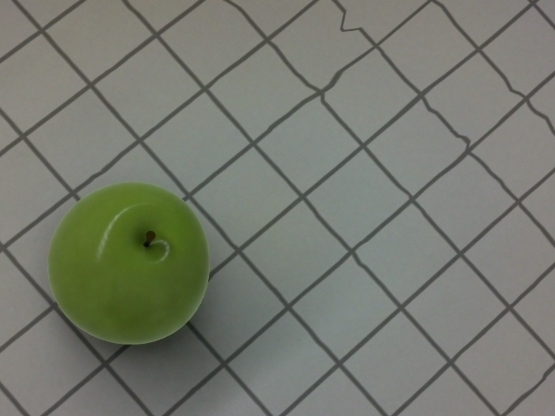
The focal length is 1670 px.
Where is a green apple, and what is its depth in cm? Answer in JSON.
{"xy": [113, 245], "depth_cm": 78.7}
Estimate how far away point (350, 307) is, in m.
0.886
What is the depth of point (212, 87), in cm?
90.5
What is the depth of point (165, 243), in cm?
79.7
